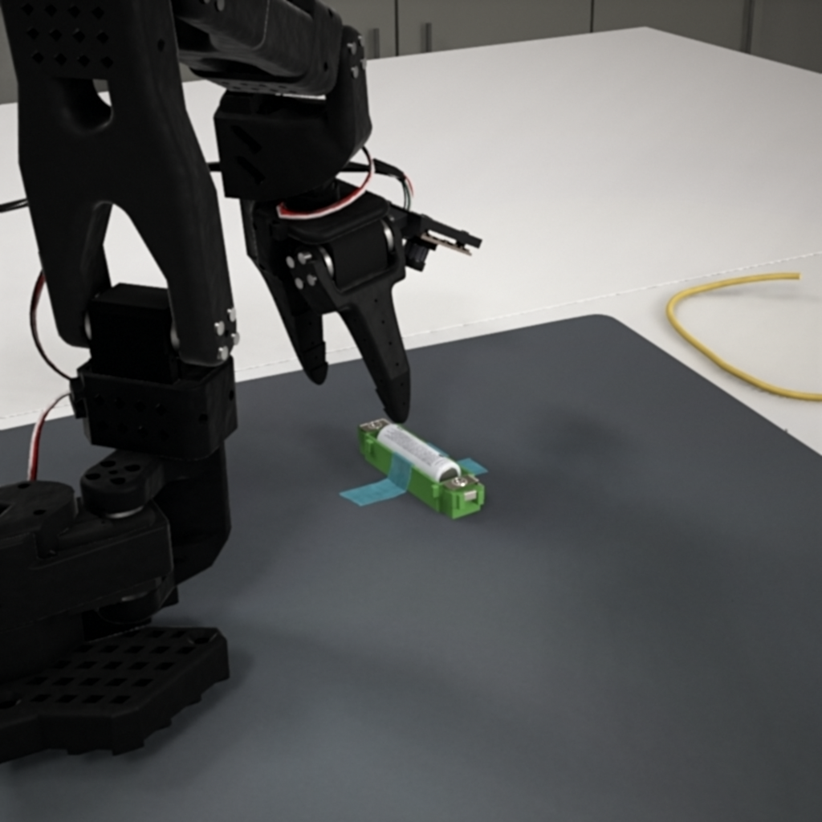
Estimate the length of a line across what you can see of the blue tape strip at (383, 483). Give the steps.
True size ≈ 3.1 cm
Opposite edges: (357, 503), (411, 462)
Size in pixels = √((411 − 357)² + (503 − 462)²) = 68 px
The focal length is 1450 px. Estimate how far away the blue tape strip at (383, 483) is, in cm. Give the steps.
Distance = focal length × true size ÷ size in pixels = 1450 × 3.1 ÷ 68 = 66.1 cm
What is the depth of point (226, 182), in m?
0.625
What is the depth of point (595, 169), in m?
1.145
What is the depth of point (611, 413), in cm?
73.7
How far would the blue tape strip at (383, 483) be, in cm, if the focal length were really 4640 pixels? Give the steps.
Distance = focal length × true size ÷ size in pixels = 4640 × 3.1 ÷ 68 = 211.5 cm
